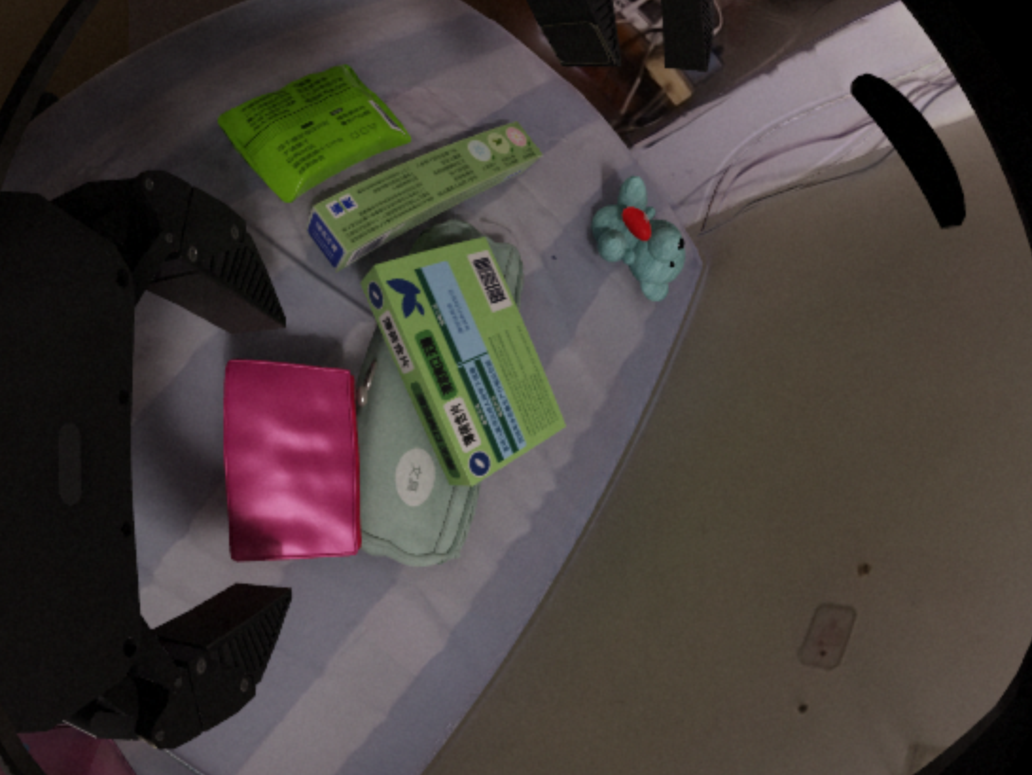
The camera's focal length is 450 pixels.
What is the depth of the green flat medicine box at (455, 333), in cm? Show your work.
Actual size: about 12.2 cm
Opposite edges: (419, 252), (511, 460)
Size in pixels = sqrt((511 - 419)^2 + (460 - 252)^2) = 227 px
Distance = focal length * actual size / size in pixels = 450 * 12.2 / 227 = 24.2 cm
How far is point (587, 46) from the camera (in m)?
0.126
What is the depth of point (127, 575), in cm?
6.4
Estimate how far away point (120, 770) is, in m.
0.160
